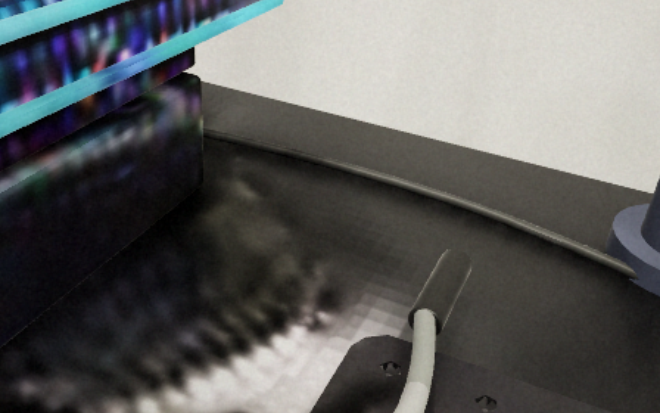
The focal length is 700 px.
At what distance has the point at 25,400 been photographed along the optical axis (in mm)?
183

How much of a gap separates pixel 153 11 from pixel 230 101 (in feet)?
0.461

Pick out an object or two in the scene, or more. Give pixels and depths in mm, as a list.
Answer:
- white cord [420, 387]: 159 mm

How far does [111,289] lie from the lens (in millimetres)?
224

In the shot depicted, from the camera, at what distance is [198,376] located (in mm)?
195

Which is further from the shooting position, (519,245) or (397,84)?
(397,84)

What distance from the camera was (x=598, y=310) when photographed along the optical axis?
23.5cm

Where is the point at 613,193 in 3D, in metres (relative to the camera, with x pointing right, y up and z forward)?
(0.121, 0.005, 0.304)

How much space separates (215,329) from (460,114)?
1.213 ft

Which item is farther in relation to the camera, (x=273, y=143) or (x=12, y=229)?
(x=273, y=143)

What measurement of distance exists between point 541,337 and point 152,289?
12.4 cm

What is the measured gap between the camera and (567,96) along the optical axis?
1.643 ft

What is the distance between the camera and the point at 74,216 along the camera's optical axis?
0.211 metres

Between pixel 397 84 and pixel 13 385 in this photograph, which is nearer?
pixel 13 385

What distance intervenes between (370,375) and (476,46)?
0.378m

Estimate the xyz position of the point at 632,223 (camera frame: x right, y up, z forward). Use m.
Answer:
(0.112, -0.006, 0.264)

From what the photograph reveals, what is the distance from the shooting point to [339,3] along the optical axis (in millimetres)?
541

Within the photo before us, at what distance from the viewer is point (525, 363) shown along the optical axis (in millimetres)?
210
